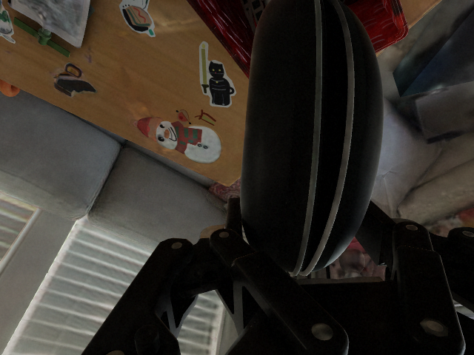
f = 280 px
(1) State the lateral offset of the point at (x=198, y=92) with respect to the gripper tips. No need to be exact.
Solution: 9 centimeters left
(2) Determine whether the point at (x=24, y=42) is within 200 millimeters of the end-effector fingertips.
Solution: No
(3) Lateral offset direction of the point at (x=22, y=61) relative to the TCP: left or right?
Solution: Left
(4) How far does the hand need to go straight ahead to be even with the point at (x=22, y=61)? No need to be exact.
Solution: About 29 centimeters
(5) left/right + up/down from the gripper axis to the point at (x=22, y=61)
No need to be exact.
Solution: 33 centimeters left, 9 centimeters up
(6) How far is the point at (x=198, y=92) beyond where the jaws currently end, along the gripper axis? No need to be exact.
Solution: About 27 centimeters
